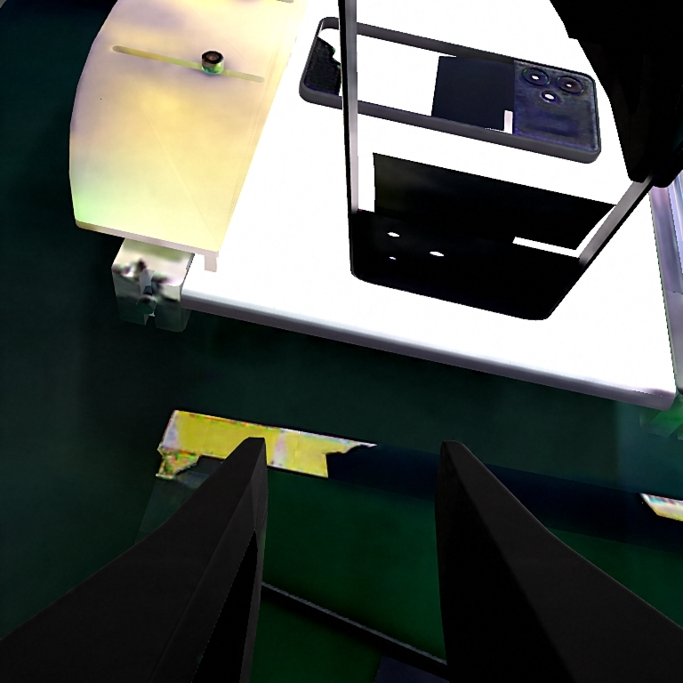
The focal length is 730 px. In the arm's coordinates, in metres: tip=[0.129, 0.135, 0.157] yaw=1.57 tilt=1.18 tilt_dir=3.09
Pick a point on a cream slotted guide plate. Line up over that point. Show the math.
Cream slotted guide plate: at (162, 128)
Where the gripper would land: below the picture
Offset right in the picture ≈ -0.074 m
Offset up in the picture ≈ 0.228 m
Picture right, in the arm's axes = (cos(yaw), sin(yaw)) = (cos(1.57), sin(1.57)) = (0.001, 1.000)
Picture up, in the arm's axes = (-sin(yaw), cos(yaw)) = (-1.000, 0.001)
Move = offset right · picture right + offset up · picture up = -0.074 · (0.001, 1.000) + 0.228 · (-1.000, 0.001) = (-0.228, -0.074) m
New position = tip + move = (0.129, 0.135) + (-0.228, -0.074) = (-0.099, 0.061) m
Distance to move = √((-0.228)² + (-0.074)²) = 0.240 m
Already lined up (within 0.02 m)? 0.240 ≥ 0.02, so no
